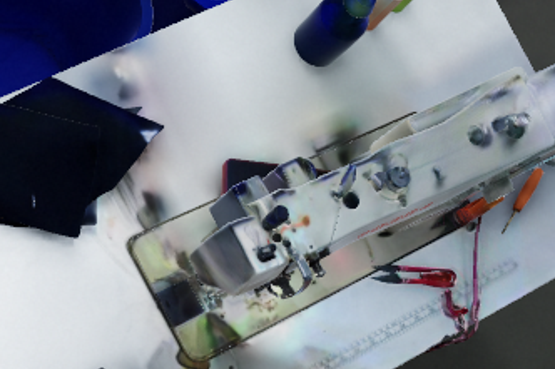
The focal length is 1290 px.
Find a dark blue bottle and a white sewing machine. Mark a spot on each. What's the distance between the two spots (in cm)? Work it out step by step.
Dark blue bottle: at (316, 45), depth ≈ 168.1 cm
White sewing machine: at (381, 194), depth ≈ 146.6 cm
Gap across the image ≈ 22.5 cm
Depth gap = 168.1 − 146.6 = 21.5 cm
Total distance = √(gap across the image² + depth gap²) = √(22.5² + 21.5²) = 31.1 cm
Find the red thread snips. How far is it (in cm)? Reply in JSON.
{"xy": [432, 272], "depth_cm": 171.7}
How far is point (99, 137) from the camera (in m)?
1.591
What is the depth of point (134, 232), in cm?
160.3
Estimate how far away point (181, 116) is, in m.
1.656
